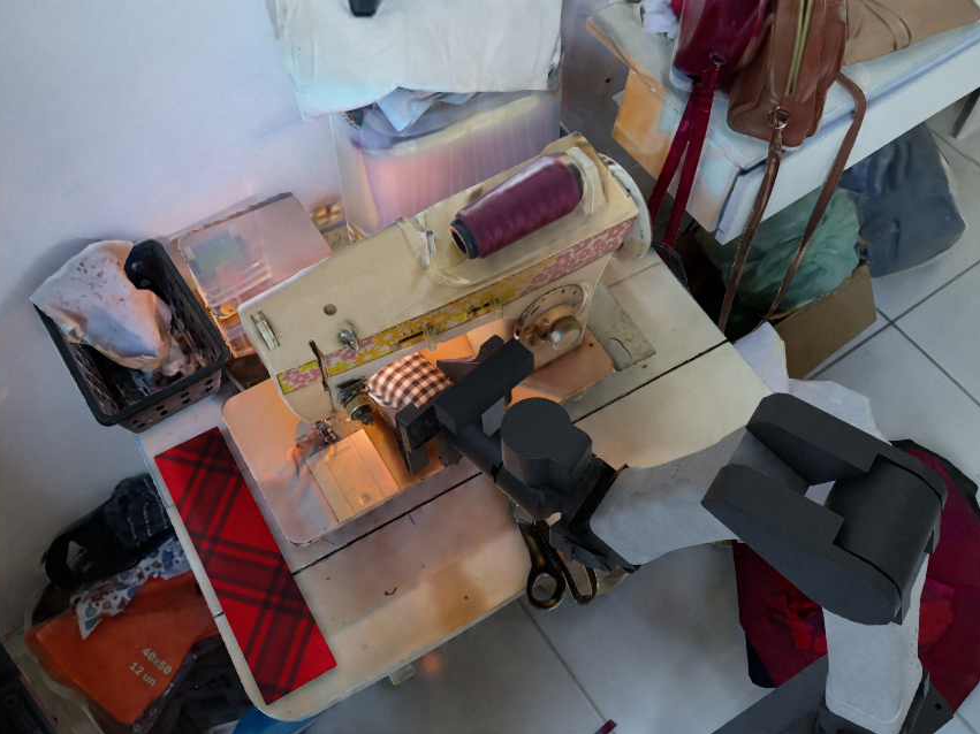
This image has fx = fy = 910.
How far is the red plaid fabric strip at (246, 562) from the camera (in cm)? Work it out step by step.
Real size ≈ 7.2 cm
Edge pixels: (209, 581), (278, 547)
Apparent size = sqrt((278 - 209)^2 + (581 - 547)^2) = 77 px
Depth = focal length * real size / apparent size = 910 * 7.2 / 77 = 85.1 cm
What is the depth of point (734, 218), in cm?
107.6
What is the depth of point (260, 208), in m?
1.04
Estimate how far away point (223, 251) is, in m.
1.00
